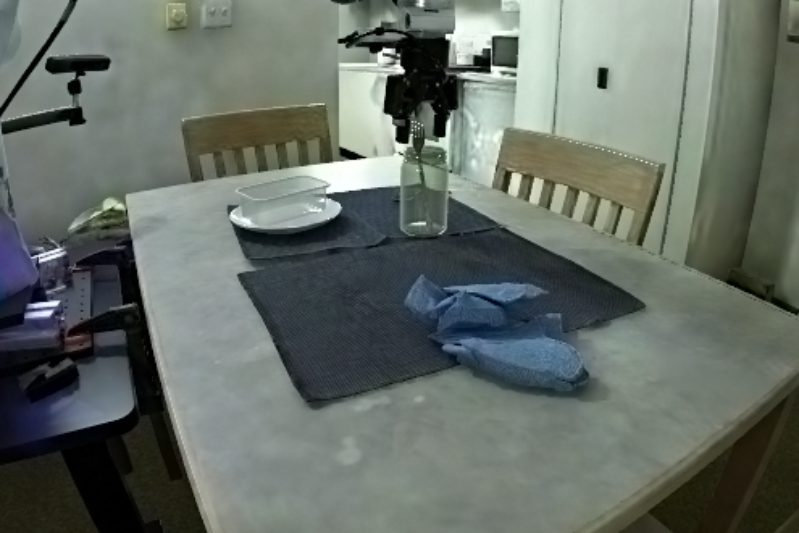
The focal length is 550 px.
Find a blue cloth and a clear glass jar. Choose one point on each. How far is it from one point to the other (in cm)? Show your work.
Blue cloth: at (535, 362), depth ~ 51.9 cm
Clear glass jar: at (426, 189), depth ~ 85.2 cm
Offset in the image plane ~ 25.0 cm
Depth offset = 85.2 - 51.9 = 33.3 cm
Distance = sqrt(offset in the image plane**2 + depth offset**2) = sqrt(25.0**2 + 33.3**2) = 41.6 cm
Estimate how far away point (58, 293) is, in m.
0.68
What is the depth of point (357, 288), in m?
0.70
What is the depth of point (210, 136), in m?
1.31
